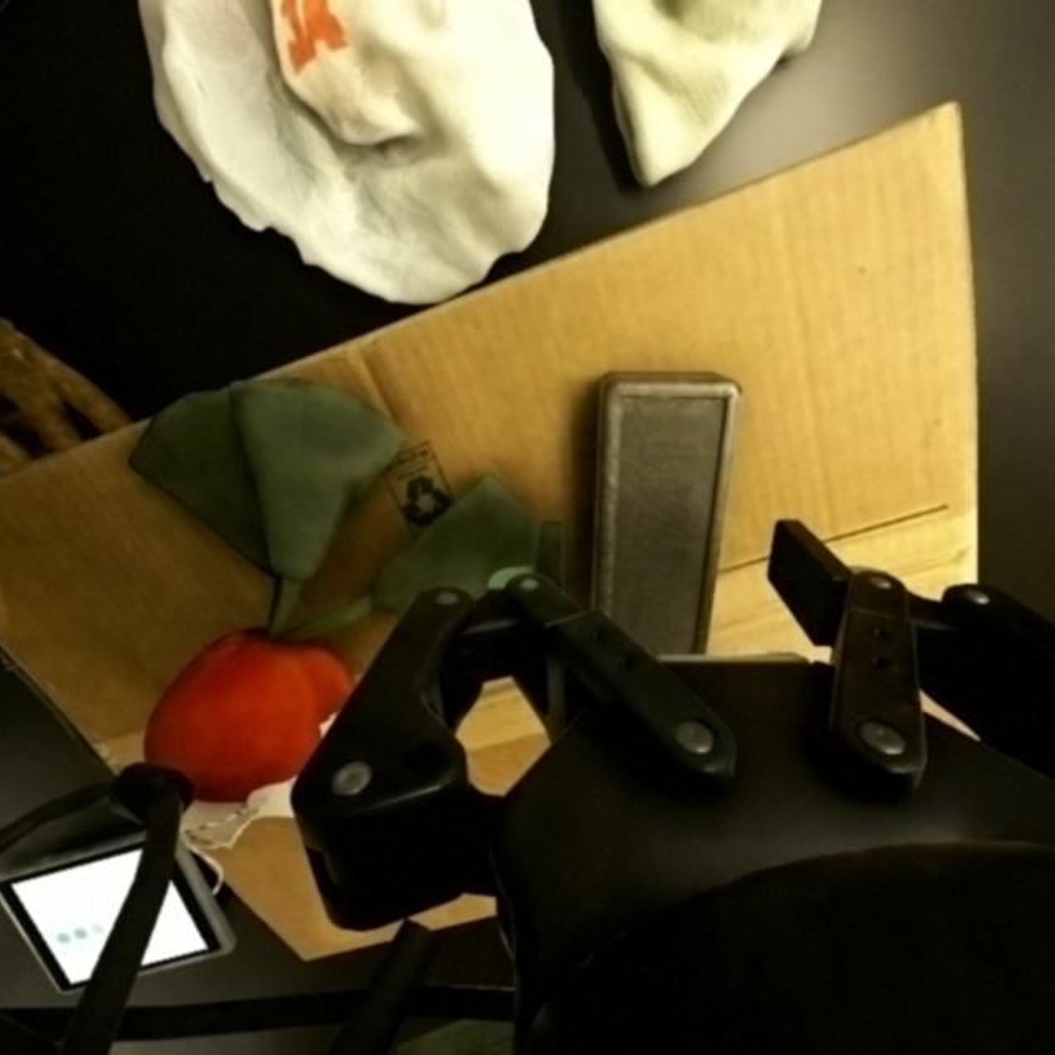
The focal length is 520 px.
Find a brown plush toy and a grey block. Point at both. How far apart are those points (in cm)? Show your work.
Brown plush toy: at (27, 388), depth ≈ 41.4 cm
Grey block: at (650, 510), depth ≈ 20.3 cm
Gap across the image ≈ 47.6 cm
Depth gap = 41.4 - 20.3 = 21.1 cm
Straight-line distance = √(gap across the image² + depth gap²) = √(47.6² + 21.1²) = 52.1 cm
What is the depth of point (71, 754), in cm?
63.7
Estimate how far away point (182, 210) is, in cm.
40.9
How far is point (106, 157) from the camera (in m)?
0.395
